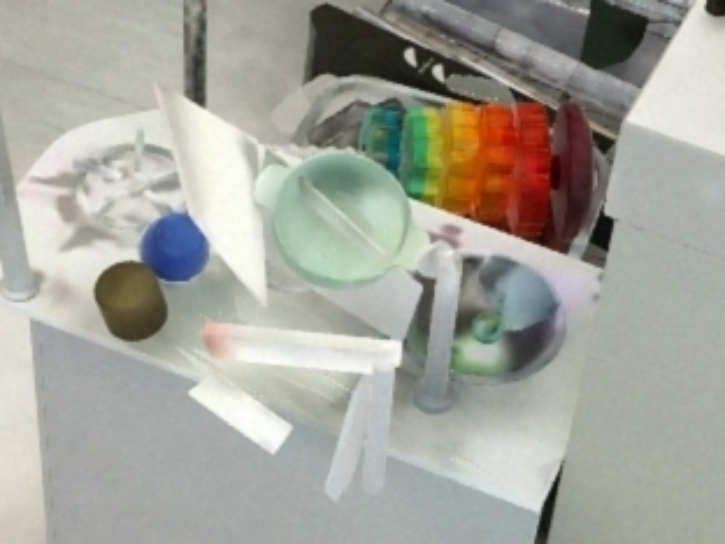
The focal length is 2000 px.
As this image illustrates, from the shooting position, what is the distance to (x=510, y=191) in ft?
7.023

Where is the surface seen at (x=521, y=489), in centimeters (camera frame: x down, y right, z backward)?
(18.7, 13.7, -170.9)

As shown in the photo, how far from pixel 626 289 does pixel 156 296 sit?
0.440 meters

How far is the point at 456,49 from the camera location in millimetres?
2527

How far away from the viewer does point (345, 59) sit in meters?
2.405

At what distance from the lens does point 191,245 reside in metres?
1.763

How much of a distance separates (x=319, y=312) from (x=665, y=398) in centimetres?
36.3

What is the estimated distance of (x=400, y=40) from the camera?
241.0 centimetres

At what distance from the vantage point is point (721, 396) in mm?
1586

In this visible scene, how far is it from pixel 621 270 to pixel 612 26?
29.8cm

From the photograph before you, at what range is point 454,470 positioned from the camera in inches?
67.61

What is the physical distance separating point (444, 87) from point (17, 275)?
2.379 feet

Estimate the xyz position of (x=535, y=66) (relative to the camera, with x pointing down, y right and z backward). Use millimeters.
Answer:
(-256, 216, -2506)

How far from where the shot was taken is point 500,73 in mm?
2504

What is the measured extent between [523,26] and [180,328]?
3.020ft

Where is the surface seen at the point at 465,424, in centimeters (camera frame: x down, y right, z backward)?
(13.4, 9.1, -175.3)

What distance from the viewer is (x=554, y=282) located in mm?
1878
